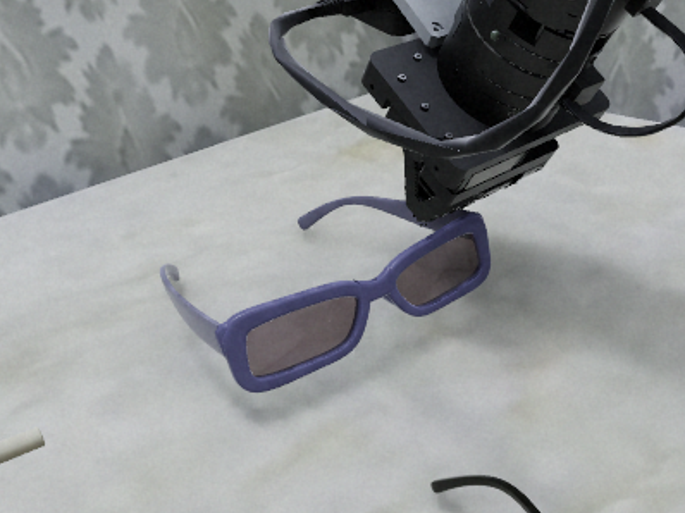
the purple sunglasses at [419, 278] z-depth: 0.380 m
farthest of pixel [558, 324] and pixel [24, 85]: Pixel [24, 85]
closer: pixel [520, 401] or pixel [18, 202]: Pixel [520, 401]
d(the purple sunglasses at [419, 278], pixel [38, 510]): 0.178 m
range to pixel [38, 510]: 0.321 m
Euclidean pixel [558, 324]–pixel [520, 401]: 0.064 m
